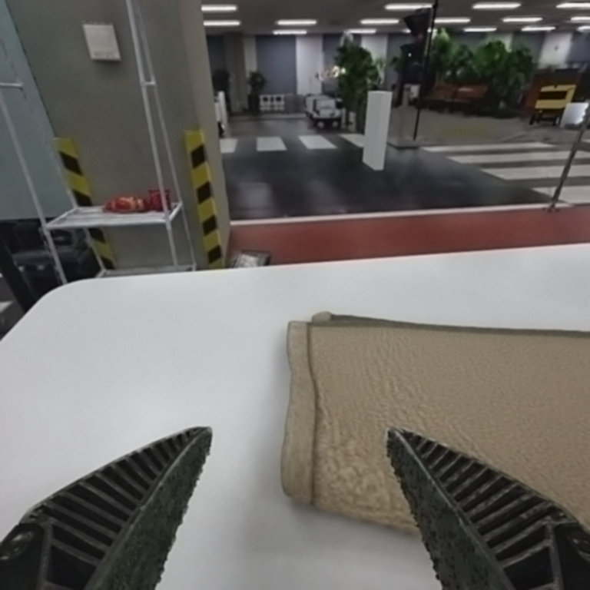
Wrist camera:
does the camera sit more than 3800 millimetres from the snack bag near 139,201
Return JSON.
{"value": false}
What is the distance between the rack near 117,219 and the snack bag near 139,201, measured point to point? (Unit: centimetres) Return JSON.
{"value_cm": 13.6}
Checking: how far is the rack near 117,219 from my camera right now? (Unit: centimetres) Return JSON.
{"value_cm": 156.3}
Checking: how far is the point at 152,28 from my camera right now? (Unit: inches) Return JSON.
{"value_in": 56.7}
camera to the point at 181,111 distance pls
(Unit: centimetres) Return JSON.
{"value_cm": 161.4}
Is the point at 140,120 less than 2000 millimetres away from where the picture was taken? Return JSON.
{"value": true}
